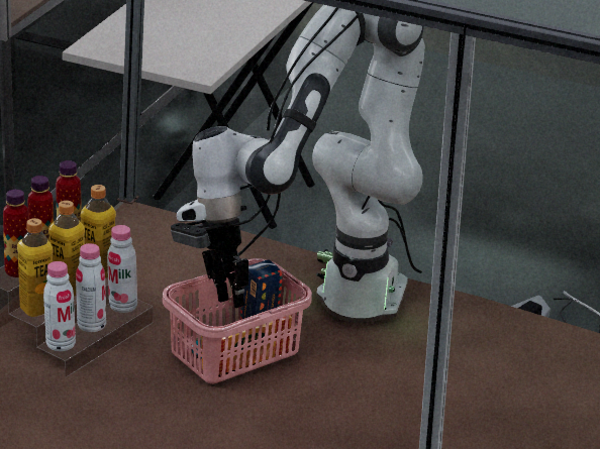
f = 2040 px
Question: Need the closer of the point at (427, 11) and the white bottle at (90, 290) to the camera.
Answer: the point at (427, 11)

Question: Need the closer of the pink basket at (209, 291) and the point at (201, 32) to the camera.
Answer: the pink basket at (209, 291)

Question: Need the closer of the point at (338, 448) and the point at (134, 177) to the camera.
Answer: the point at (338, 448)

Question: How long would a straight line from the pink basket at (209, 291) to the white bottle at (90, 290) be?
Answer: about 0.26 m

Question: The point at (345, 186) is how far from the camera?
Answer: about 4.30 m

Question: From the camera's point of view, is the point at (389, 345) more than 2 m away? (Y/N)
Answer: Y

